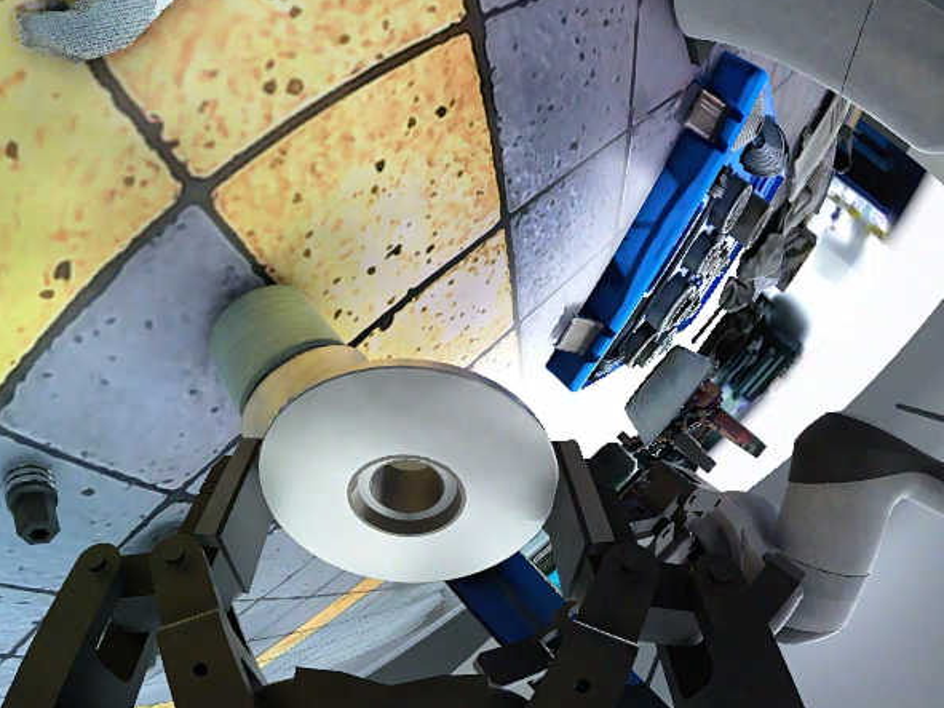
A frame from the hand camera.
**Question:** Alignment to the black hex fitting at (35,478), two components please: lateral and vertical.
**Answer:** Left 19.8 centimeters, down 5.2 centimeters.

**Question:** Straight-line distance, gripper fingertips to the silver adjustable wrench at (111,10)?
**Answer:** 16.4 centimeters.

**Question:** How far should the end effector advance along its axis to be level with the black hex fitting at (35,478)?
**Answer:** 2.4 centimeters.

